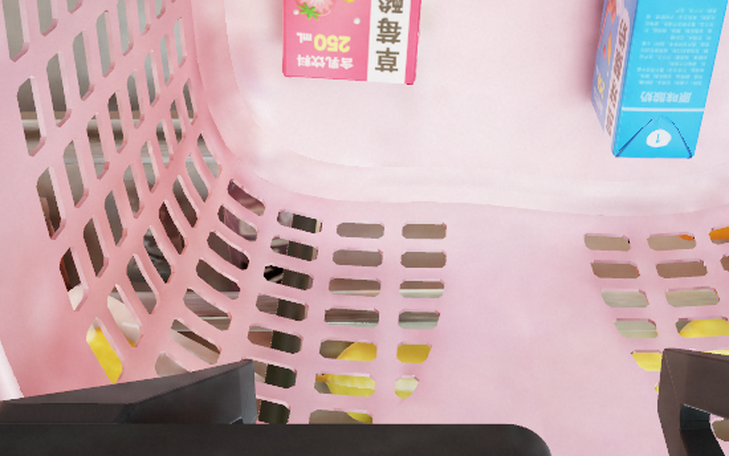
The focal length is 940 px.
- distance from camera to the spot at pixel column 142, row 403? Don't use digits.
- Twelve centimetres.
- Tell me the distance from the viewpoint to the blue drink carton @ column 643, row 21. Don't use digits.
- Forty-one centimetres.
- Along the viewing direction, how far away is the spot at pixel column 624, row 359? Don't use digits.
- Forty-three centimetres.
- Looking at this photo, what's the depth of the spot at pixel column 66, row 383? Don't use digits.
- Thirty-three centimetres.
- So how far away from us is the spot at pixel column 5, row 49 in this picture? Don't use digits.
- Twenty-nine centimetres.
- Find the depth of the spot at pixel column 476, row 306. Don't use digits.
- Forty-six centimetres.
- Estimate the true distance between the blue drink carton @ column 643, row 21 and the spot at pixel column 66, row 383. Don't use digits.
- Twenty-eight centimetres.
